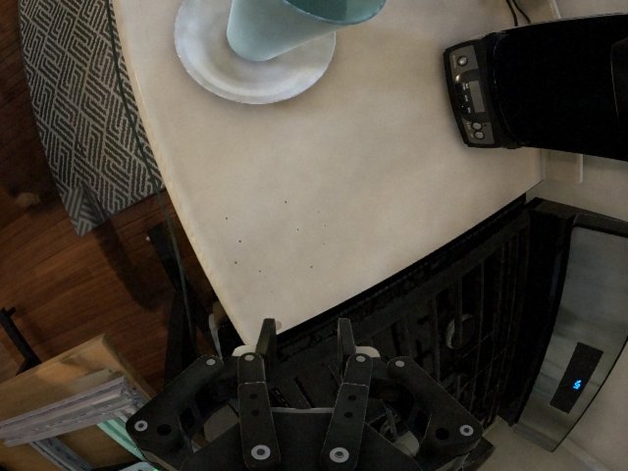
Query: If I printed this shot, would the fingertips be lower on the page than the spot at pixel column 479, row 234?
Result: Yes.
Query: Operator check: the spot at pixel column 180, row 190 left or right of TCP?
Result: Easy: left.
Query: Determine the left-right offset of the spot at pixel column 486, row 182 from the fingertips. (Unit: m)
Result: It's 0.265 m right.
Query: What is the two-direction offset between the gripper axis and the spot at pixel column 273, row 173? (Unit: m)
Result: 0.033 m left and 0.090 m up.
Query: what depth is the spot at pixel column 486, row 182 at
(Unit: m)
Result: It's about 0.376 m away.
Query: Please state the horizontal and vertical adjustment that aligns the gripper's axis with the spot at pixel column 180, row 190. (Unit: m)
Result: Shift 0.113 m left and 0.080 m up.
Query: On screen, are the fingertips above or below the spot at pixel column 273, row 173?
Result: The fingertips appear below the spot at pixel column 273, row 173 in the shot.
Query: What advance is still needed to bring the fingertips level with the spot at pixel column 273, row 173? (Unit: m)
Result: 0.115 m.
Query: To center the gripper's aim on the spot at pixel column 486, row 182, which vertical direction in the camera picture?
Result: The answer is up.
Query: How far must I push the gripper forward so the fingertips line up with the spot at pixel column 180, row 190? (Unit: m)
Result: 0.082 m ahead.
